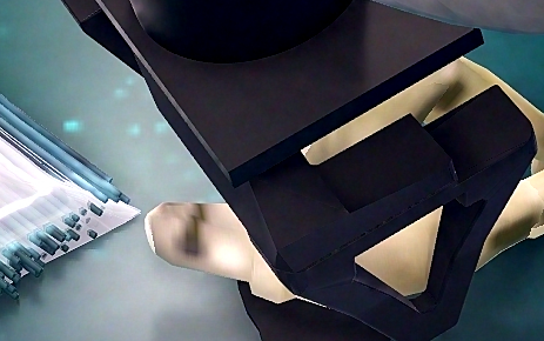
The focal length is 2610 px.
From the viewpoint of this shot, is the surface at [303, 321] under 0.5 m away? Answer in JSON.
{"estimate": false}

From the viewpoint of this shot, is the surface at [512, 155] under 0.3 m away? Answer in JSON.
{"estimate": false}

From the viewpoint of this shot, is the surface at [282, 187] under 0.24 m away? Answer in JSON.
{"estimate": false}

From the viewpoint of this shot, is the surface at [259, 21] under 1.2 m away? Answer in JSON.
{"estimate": true}

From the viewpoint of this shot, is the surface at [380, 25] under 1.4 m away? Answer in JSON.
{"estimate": true}

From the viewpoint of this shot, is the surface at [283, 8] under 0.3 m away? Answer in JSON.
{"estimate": false}

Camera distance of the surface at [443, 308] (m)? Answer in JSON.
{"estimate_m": 0.644}

